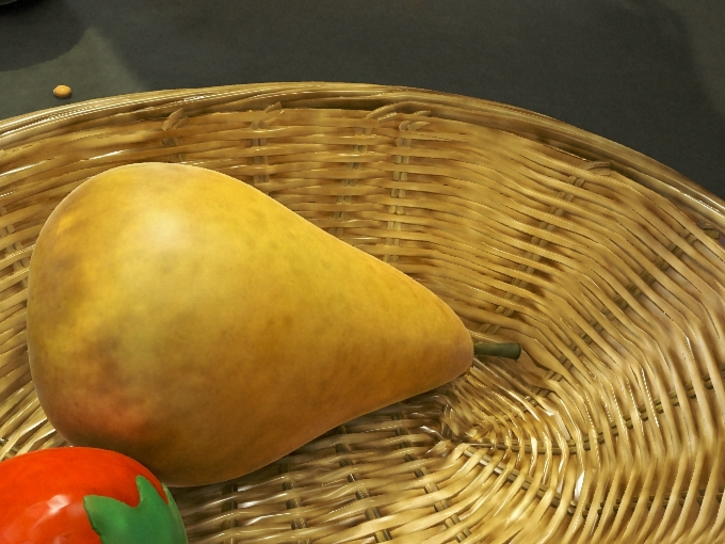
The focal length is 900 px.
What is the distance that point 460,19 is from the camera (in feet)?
1.28

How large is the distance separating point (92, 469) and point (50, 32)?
0.24m

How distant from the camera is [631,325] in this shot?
0.739ft

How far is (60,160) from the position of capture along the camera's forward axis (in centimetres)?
21.2

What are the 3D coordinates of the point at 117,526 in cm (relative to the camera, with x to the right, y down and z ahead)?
(-4.1, 4.2, 15.0)

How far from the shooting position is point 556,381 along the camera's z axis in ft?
0.76

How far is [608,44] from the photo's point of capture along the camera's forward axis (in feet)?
1.28

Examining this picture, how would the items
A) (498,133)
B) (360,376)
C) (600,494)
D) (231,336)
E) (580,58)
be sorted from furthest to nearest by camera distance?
(580,58)
(498,133)
(600,494)
(360,376)
(231,336)

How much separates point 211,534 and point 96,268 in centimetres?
6.3

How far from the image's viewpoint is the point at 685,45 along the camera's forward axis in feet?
1.31

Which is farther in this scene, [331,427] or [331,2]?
[331,2]

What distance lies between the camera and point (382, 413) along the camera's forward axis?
0.22 metres

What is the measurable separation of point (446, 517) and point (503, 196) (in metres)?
0.09

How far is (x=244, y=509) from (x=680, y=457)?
3.81 inches

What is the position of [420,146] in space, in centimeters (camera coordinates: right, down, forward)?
(1.5, -3.3, 23.7)

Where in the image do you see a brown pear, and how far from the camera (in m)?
(255, 357), 0.171 m

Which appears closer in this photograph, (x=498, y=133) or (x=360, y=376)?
(x=360, y=376)

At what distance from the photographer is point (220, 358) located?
0.17m
